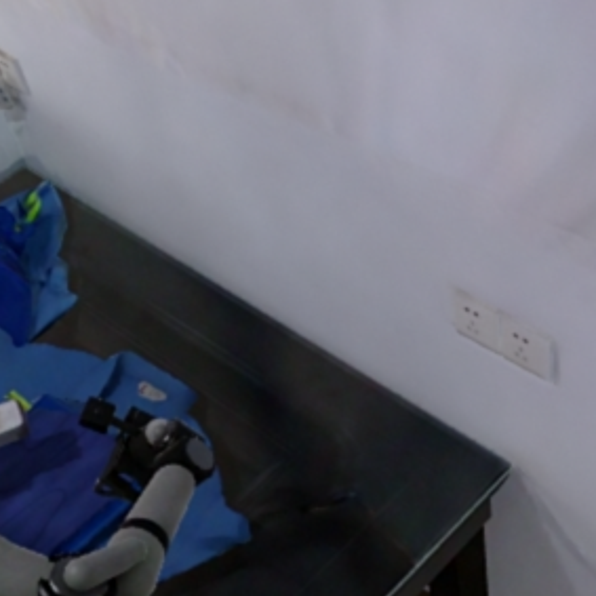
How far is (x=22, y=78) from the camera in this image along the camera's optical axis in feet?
7.490

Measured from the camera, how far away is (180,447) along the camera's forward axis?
1.401 meters

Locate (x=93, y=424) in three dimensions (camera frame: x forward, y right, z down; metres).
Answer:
(1.515, -0.283, 0.175)

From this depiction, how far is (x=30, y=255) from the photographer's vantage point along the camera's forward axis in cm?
233.0

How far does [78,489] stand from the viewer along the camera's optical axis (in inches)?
72.30

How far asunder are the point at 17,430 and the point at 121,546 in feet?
2.112

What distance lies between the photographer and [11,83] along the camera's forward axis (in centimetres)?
233.0

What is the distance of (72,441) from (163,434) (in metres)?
0.506

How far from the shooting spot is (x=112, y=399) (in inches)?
79.49

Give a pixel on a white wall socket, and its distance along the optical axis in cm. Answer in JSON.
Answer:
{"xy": [500, 327], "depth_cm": 155.3}

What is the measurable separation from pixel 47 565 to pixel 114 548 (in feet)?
0.243

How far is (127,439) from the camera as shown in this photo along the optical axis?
1.553 m

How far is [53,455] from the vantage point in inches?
74.78

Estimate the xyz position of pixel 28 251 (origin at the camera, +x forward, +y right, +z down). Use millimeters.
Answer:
(2339, -569, -96)
